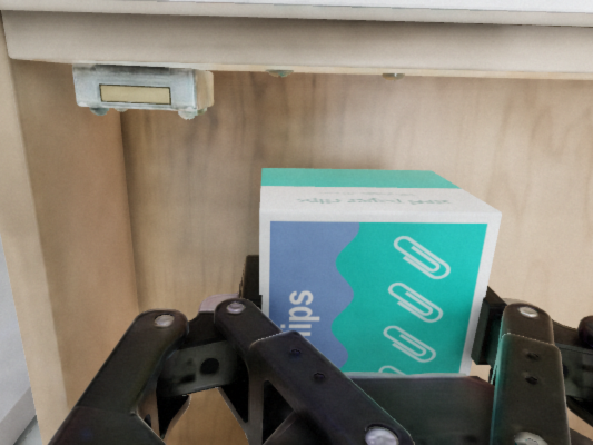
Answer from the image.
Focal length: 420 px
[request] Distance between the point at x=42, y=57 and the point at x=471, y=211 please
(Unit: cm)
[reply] 13.2
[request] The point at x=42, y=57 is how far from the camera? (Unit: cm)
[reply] 12.1
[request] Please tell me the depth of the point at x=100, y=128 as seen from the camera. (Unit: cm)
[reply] 18.5
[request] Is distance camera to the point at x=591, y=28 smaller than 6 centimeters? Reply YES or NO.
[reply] NO.
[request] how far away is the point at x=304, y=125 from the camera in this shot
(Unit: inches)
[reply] 8.3
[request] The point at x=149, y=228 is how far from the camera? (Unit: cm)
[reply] 22.6
